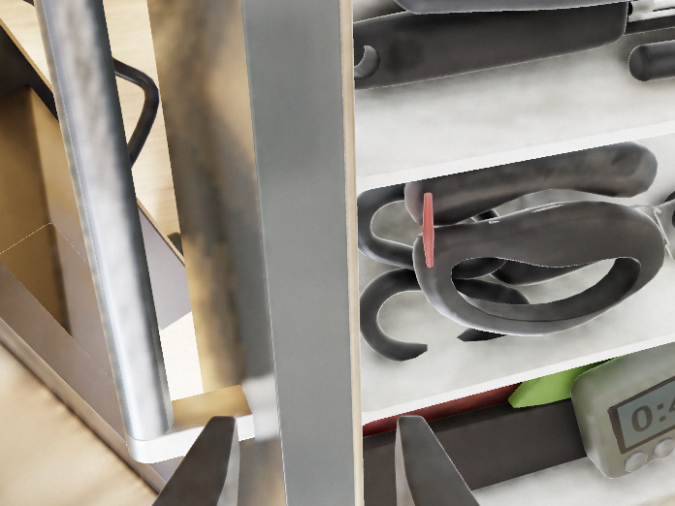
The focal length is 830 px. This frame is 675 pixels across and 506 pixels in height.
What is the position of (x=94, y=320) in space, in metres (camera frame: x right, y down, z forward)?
(-0.145, 0.040, 0.494)

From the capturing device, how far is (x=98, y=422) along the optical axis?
13.38 inches

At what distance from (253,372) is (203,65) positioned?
81 millimetres

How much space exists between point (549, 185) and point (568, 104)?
29 mm

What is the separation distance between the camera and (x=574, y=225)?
0.287 m

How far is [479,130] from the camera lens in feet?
0.895

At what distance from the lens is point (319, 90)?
160 mm

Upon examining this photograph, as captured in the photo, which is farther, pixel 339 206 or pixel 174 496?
pixel 339 206

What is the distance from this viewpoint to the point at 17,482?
12.80 inches

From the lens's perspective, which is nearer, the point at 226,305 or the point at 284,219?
the point at 284,219

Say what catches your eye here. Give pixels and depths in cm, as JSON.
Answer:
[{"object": "black utensil", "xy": [622, 176], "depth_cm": 29.8}]

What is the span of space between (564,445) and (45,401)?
0.230 meters

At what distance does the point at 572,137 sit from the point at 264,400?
0.134 m

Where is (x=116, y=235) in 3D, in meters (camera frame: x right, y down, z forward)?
(-0.053, -0.004, 0.198)

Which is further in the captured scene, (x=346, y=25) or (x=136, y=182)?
(x=136, y=182)

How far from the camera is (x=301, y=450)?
0.669 ft

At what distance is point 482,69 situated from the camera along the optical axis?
28.2cm

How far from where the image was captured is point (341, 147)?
168mm
